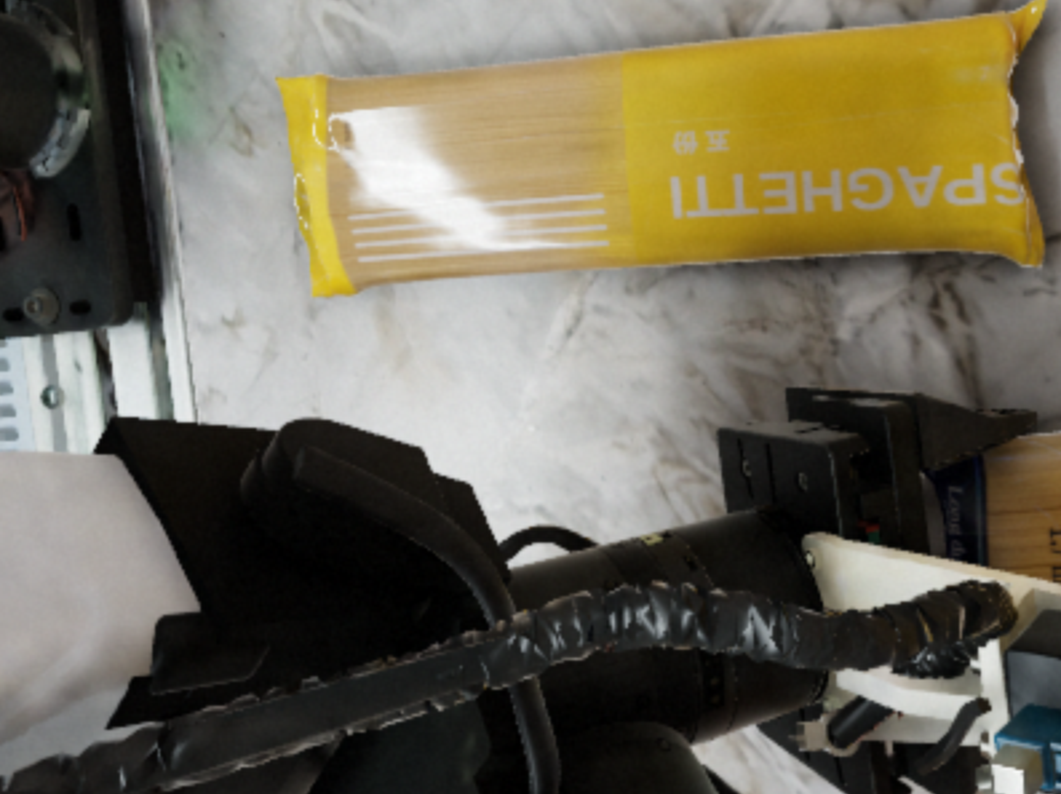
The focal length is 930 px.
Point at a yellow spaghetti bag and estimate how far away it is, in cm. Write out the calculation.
Location: (436, 193)
Endpoints: (297, 210), (1017, 133)
Span in the image = √((1017 - 297)² + (210 - 133)²) = 724 px
Real span ≈ 26.1 cm
Distance = focal length × real span / span in the image = 930 × 26.1 / 724 = 33.5 cm
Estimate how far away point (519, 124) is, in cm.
33.5
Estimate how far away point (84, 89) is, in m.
0.38
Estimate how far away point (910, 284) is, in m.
0.33
